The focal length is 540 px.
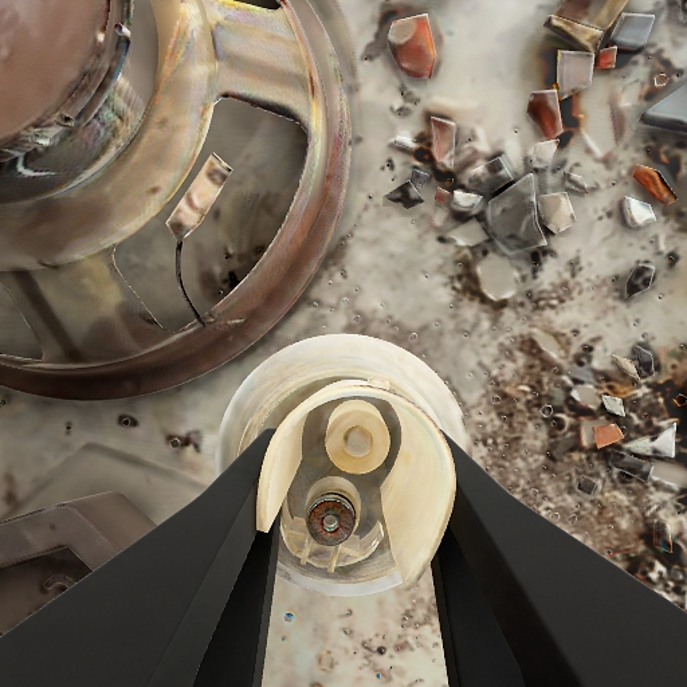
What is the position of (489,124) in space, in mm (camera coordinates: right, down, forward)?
(59, -89, 219)

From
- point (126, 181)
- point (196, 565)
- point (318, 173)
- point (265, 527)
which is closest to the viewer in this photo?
point (196, 565)

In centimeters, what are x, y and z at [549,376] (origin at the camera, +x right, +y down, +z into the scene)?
(8.1, 1.3, 21.2)

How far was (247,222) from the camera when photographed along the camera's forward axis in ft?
0.717

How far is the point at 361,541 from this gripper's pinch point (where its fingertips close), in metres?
0.038

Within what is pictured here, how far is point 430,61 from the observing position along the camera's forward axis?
0.707ft

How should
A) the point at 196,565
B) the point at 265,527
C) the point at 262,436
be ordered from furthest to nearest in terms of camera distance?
the point at 262,436, the point at 265,527, the point at 196,565

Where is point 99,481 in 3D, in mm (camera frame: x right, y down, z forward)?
(-96, 54, 214)

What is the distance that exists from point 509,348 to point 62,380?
17.5cm

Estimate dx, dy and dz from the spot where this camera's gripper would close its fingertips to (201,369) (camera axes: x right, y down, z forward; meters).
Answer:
(-0.057, -0.013, 0.092)

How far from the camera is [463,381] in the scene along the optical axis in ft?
0.699

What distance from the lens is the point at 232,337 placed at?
210 mm

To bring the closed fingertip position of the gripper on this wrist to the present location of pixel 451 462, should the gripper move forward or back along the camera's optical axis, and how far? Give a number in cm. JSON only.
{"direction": "back", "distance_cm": 3.3}

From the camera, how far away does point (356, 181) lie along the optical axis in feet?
0.717

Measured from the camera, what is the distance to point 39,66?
13.2 cm

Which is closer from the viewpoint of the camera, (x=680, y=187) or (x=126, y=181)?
(x=126, y=181)

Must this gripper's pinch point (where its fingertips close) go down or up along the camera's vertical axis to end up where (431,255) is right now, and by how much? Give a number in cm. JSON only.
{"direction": "up", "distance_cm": 5.8}

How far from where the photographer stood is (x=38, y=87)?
0.433 feet

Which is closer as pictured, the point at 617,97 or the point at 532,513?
the point at 532,513

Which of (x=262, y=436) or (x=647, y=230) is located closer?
(x=262, y=436)

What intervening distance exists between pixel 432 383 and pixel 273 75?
0.117m

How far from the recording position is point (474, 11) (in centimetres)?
22.2

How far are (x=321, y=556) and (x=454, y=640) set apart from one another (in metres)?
0.051

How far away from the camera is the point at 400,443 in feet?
0.479

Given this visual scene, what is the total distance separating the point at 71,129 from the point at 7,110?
14mm

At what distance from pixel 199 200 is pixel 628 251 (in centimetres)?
16.4

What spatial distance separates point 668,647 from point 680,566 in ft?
0.641
